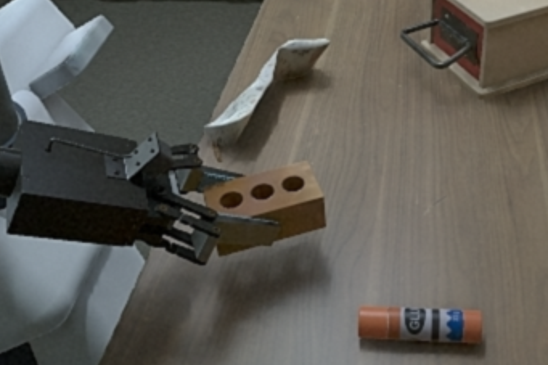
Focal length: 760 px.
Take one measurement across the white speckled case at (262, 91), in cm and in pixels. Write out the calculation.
Physical span ≈ 18.2 cm
Edges: (212, 144), (312, 40)
Span in pixels = √((312 − 212)² + (144 − 40)²) = 144 px
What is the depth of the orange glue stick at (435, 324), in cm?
63.9
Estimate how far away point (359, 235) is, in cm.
75.1
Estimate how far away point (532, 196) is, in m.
0.800
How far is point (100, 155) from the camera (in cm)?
61.6
